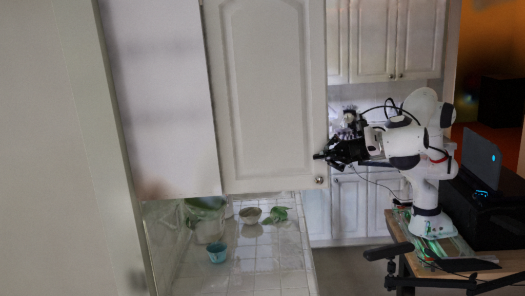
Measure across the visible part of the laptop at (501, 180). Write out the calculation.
Real size ≈ 40.6 cm
Opposite edges: (462, 146), (523, 200)
Apparent size = √((523 − 462)² + (200 − 146)²) = 81 px
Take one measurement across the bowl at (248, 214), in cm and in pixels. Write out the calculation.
Real size ≈ 11.9 cm
Opposite edges: (238, 215), (260, 215)
Apparent size = 260 − 238 = 22 px
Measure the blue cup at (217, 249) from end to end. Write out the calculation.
Real size ≈ 10.3 cm
Opposite edges: (213, 242), (223, 261)
Apparent size = √((223 − 213)² + (261 − 242)²) = 21 px
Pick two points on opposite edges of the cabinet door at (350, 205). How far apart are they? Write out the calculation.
Real size ≈ 29.6 cm
Opposite edges: (331, 206), (366, 205)
Apparent size = √((366 − 331)² + (206 − 205)²) = 35 px
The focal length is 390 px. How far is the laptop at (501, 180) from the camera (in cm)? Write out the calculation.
Distance = focal length × real size ÷ apparent size = 390 × 40.6 ÷ 81 = 195.5 cm
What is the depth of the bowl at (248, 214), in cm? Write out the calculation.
Distance = focal length × real size ÷ apparent size = 390 × 11.9 ÷ 22 = 211.0 cm
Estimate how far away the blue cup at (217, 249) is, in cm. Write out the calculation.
Distance = focal length × real size ÷ apparent size = 390 × 10.3 ÷ 21 = 191.3 cm
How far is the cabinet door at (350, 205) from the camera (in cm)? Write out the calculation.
Distance = focal length × real size ÷ apparent size = 390 × 29.6 ÷ 35 = 329.8 cm
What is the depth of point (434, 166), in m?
1.750
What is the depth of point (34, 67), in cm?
118.3
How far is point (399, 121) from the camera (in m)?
1.238
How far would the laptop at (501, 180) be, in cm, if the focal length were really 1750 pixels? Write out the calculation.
Distance = focal length × real size ÷ apparent size = 1750 × 40.6 ÷ 81 = 877.2 cm
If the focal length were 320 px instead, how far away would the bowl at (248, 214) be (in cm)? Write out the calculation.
Distance = focal length × real size ÷ apparent size = 320 × 11.9 ÷ 22 = 173.1 cm
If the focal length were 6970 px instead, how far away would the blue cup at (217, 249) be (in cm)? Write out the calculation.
Distance = focal length × real size ÷ apparent size = 6970 × 10.3 ÷ 21 = 3418.6 cm
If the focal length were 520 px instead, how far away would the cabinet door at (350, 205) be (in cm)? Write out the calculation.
Distance = focal length × real size ÷ apparent size = 520 × 29.6 ÷ 35 = 439.8 cm
